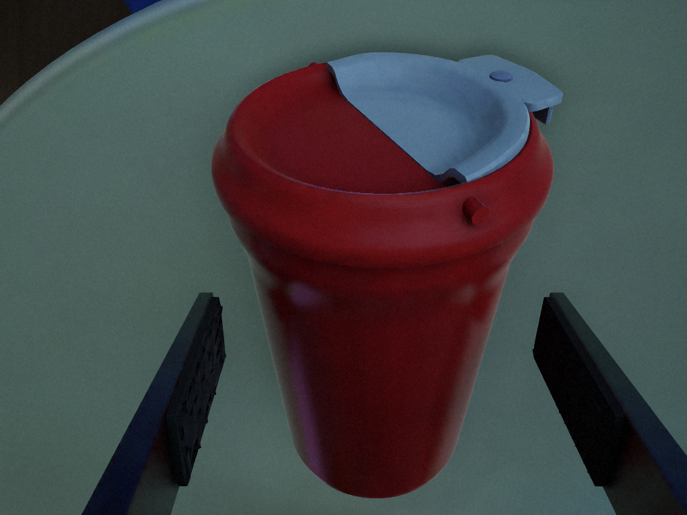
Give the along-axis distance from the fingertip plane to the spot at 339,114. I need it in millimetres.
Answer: 14 millimetres
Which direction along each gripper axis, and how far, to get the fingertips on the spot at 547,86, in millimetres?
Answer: right: 43 millimetres, then up: 70 millimetres, then forward: 9 millimetres
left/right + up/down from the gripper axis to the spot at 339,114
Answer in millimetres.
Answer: left: 12 millimetres, then up: 62 millimetres
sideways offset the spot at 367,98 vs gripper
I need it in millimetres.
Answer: left: 4 millimetres
